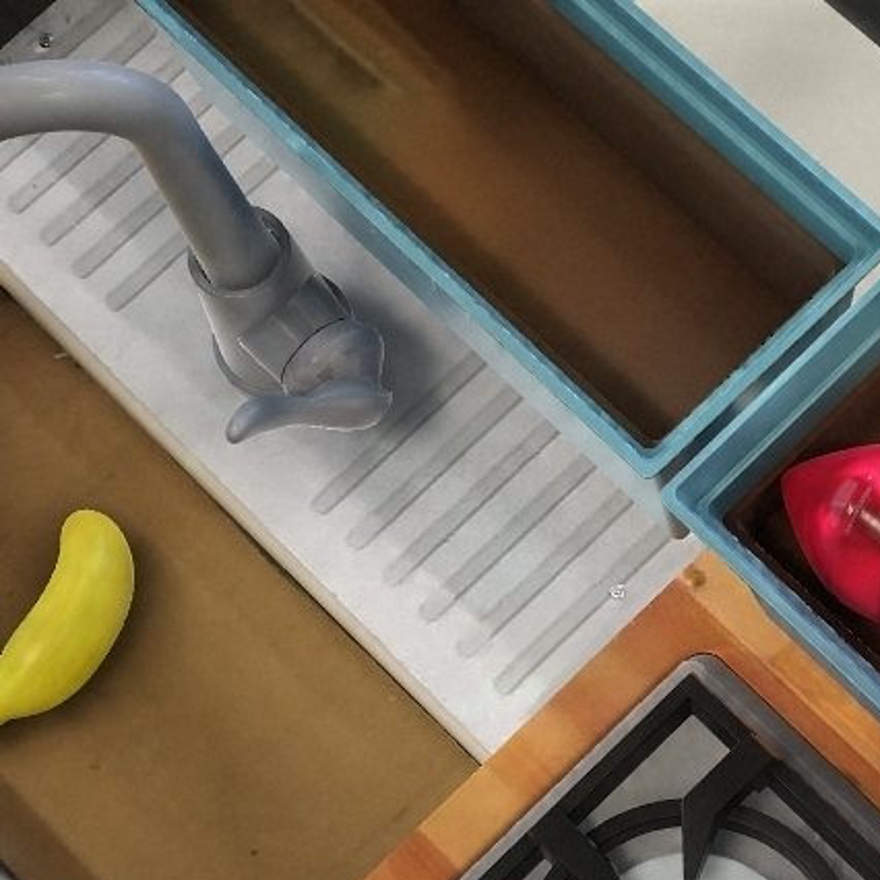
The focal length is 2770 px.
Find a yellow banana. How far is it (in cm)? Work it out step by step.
Pixel: (75, 595)
Endpoints: (25, 716), (117, 525)
Span in the image = sqrt((117 - 25)**2 + (716 - 525)**2) = 212 px
Actual span ~ 7.9 cm
Distance = focal length * actual span / span in the image = 2770 * 7.9 / 212 = 103.2 cm
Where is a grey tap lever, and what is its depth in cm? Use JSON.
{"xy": [317, 399], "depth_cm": 88.8}
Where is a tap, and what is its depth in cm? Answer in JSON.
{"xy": [224, 232], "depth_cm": 85.8}
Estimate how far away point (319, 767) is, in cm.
101.6
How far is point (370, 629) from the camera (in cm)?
93.3
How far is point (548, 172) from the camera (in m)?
0.867
